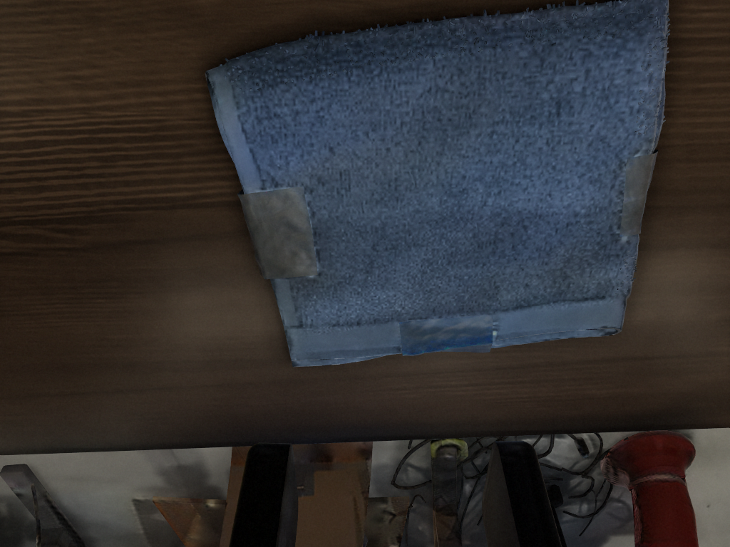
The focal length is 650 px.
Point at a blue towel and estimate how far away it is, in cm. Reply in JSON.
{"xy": [408, 245], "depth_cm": 28.4}
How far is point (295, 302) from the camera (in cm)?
30.3
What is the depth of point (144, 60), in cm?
23.4
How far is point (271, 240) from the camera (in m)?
0.281
